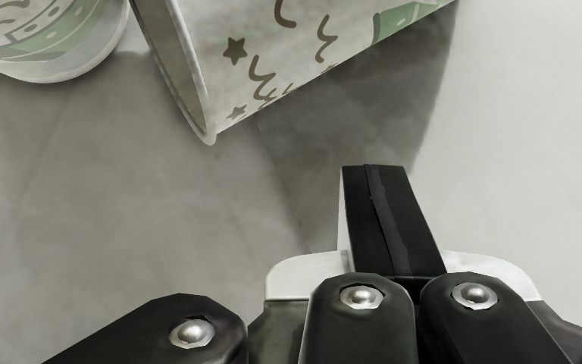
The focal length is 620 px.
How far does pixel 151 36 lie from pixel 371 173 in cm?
14.0

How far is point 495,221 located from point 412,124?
0.04 meters

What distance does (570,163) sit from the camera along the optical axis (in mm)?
219

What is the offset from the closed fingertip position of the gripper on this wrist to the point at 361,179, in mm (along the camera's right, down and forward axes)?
(-2, -6, -12)

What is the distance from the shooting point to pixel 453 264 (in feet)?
0.28

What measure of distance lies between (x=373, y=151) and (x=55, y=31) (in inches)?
4.31

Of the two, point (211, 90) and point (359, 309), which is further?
point (211, 90)

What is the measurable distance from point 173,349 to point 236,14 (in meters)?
0.10

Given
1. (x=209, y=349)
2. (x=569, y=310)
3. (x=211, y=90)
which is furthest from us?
(x=569, y=310)

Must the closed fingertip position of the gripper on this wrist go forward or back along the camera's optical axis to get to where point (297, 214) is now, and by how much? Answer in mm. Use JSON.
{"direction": "forward", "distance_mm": 101}

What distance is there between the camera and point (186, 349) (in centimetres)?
6.1

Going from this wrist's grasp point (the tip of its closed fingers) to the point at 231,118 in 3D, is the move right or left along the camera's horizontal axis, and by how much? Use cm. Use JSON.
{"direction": "left", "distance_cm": 3.1}

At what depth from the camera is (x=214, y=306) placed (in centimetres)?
6.7

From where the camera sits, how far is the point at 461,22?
22.4cm

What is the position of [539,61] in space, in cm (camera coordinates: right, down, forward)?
(8.9, -4.3, 22.3)

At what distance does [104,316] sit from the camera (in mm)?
214

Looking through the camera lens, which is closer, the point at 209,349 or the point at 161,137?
the point at 209,349

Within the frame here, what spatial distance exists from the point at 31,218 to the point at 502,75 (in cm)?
17.4

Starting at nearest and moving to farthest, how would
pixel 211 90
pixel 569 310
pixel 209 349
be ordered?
pixel 209 349, pixel 211 90, pixel 569 310

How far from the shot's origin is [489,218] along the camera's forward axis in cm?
21.6

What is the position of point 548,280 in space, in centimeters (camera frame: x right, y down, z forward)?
(8.9, 3.4, 21.4)

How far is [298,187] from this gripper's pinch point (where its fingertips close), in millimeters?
103

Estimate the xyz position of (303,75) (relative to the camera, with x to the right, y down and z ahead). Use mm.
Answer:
(4, -30, 176)

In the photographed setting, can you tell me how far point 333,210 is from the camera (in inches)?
8.50

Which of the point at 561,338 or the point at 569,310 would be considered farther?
the point at 569,310

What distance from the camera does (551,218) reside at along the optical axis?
0.711ft

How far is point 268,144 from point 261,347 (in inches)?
5.99
